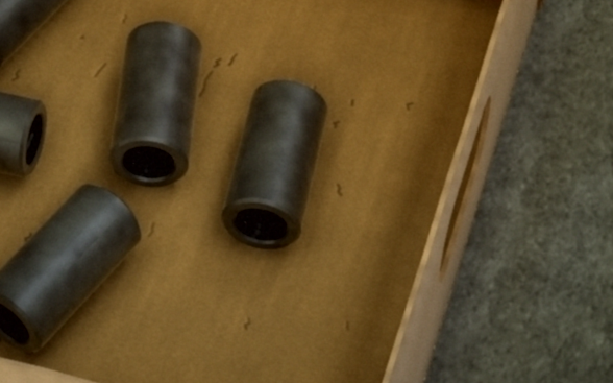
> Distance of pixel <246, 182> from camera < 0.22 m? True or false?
False
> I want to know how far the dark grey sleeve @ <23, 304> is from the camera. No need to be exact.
~0.47 m
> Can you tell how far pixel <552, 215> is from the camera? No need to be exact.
~0.51 m
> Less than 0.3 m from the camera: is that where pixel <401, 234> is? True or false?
False
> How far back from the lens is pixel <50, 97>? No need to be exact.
~0.52 m
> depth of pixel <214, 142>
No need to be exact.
~0.52 m
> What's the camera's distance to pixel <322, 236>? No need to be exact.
~0.50 m
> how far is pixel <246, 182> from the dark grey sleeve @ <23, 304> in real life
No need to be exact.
~0.06 m
